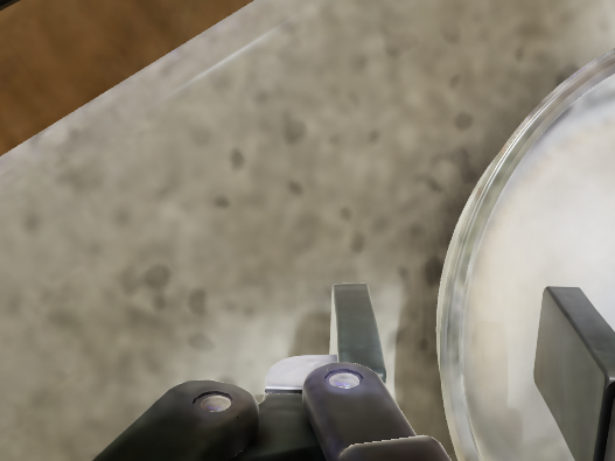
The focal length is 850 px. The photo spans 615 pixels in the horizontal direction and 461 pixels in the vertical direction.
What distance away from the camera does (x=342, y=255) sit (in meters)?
0.19

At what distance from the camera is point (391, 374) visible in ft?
0.64

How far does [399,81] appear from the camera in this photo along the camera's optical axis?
0.627 ft

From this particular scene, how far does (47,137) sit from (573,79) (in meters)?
0.11

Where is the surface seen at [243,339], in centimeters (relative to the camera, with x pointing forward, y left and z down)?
(18.7, 1.4, 2.4)

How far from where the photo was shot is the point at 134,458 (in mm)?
105

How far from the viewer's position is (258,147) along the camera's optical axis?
0.608 feet

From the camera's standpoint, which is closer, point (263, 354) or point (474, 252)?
point (474, 252)

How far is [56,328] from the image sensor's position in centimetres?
17.9

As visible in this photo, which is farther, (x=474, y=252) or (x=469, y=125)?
(x=469, y=125)

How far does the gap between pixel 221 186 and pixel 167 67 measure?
1.10 inches

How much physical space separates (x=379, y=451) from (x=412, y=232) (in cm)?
10.0

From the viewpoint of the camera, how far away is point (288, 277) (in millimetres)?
189

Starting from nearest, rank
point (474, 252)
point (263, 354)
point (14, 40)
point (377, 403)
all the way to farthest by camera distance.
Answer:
point (377, 403), point (474, 252), point (263, 354), point (14, 40)

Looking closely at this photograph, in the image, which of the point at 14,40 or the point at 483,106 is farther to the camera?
the point at 14,40

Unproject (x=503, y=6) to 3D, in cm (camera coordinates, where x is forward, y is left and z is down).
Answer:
(19.5, -4.5, -5.1)

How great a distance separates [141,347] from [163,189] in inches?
1.34

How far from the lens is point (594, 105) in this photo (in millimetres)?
199

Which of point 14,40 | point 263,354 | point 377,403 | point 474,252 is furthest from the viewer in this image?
point 14,40

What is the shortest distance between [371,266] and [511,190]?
0.123 ft

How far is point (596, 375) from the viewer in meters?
0.14

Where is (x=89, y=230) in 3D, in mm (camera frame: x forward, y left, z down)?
(179, 46, 0)

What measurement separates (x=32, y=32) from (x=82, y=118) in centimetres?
92.7
